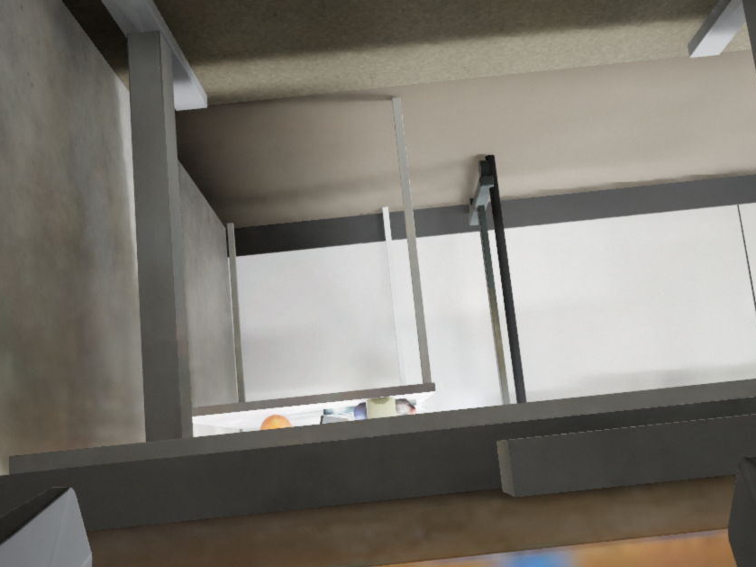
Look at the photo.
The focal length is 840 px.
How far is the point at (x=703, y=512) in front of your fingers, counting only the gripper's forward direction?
Roughly 18.4 cm ahead of the tips.

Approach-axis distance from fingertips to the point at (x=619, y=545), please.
That'd be 13.6 cm.

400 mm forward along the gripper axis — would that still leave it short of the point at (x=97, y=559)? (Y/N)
N

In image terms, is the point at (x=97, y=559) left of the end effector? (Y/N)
Y

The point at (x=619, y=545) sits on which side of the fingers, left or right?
Confirmed: right.

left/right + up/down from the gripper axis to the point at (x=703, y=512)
Move 13.1 cm to the right and 16.2 cm down.

